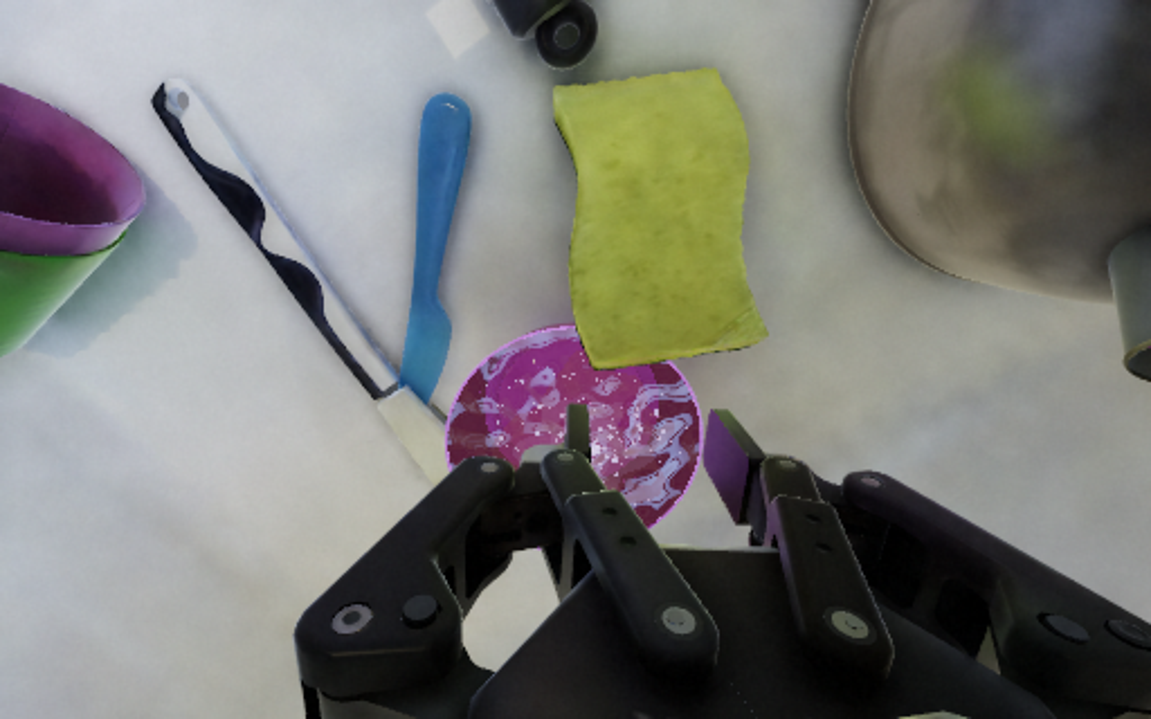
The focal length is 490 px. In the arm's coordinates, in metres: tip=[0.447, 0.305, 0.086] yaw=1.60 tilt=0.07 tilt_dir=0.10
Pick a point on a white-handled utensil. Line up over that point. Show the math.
White-handled utensil: at (243, 203)
Spot straight below the gripper: (627, 374)
Offset right in the picture: about -0.177 m
Offset up in the picture: about 0.061 m
Picture right, in the arm's axes = (cos(yaw), sin(yaw)) = (cos(1.60), sin(1.60)) = (-0.029, 1.000)
Picture up, in the arm's axes = (-sin(yaw), cos(yaw)) = (-1.000, -0.029)
Move = offset right * picture right + offset up * picture up = -0.177 * (-0.029, 1.000) + 0.061 * (-1.000, -0.029) = (-0.056, -0.179) m
Goal = tip + move = (0.447, 0.305) + (-0.056, -0.179) = (0.391, 0.126) m
Distance to move = sqrt((-0.056)^2 + (-0.179)^2) = 0.188 m
Already lined up (within 0.02 m)? 0.188 >= 0.02, so no
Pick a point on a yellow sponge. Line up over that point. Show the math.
Yellow sponge: at (662, 221)
Spot straight below the gripper: (627, 374)
Offset right in the picture: about 0.007 m
Offset up in the picture: about 0.067 m
Picture right, in the arm's axes = (cos(yaw), sin(yaw)) = (cos(1.60), sin(1.60)) = (-0.029, 1.000)
Picture up, in the arm's axes = (-sin(yaw), cos(yaw)) = (-1.000, -0.029)
Move = offset right * picture right + offset up * picture up = 0.007 * (-0.029, 1.000) + 0.067 * (-1.000, -0.029) = (-0.067, 0.005) m
Goal = tip + move = (0.447, 0.305) + (-0.067, 0.005) = (0.380, 0.310) m
Distance to move = sqrt((-0.067)^2 + 0.005^2) = 0.067 m
Already lined up (within 0.02 m)? 0.067 >= 0.02, so no
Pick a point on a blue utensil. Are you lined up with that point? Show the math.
Blue utensil: at (452, 115)
Spot straight below the gripper: (627, 374)
Offset right in the picture: about -0.082 m
Offset up in the picture: about 0.102 m
Picture right, in the arm's axes = (cos(yaw), sin(yaw)) = (cos(1.60), sin(1.60)) = (-0.029, 1.000)
Picture up, in the arm's axes = (-sin(yaw), cos(yaw)) = (-1.000, -0.029)
Move = offset right * picture right + offset up * picture up = -0.082 * (-0.029, 1.000) + 0.102 * (-1.000, -0.029) = (-0.100, -0.085) m
Goal = tip + move = (0.447, 0.305) + (-0.100, -0.085) = (0.347, 0.220) m
Distance to move = sqrt((-0.100)^2 + (-0.085)^2) = 0.131 m
Lined up (within 0.02 m)? 0.131 >= 0.02, so no
